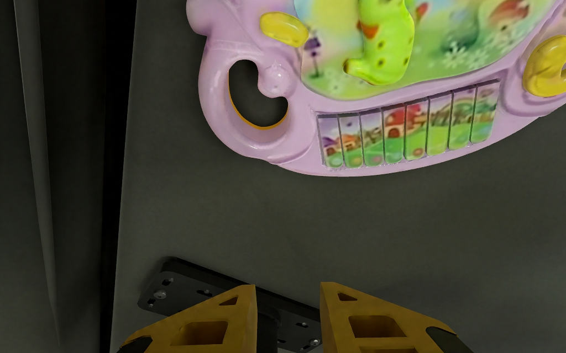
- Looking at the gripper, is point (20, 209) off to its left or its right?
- Left
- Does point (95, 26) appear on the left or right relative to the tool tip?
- Left
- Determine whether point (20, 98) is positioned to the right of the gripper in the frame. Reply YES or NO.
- NO
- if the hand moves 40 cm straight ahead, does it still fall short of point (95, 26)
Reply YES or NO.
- NO
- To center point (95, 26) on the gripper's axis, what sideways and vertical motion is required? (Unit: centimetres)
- 13.9 cm to the left, 8.2 cm up
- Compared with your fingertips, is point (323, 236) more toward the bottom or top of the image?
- Top
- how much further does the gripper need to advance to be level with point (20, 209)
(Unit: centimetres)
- 11.1 cm
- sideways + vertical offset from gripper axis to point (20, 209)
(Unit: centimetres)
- 18.7 cm to the left, 3.7 cm down
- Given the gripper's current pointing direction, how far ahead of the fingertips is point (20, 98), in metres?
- 0.101 m
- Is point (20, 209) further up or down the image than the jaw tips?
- Up
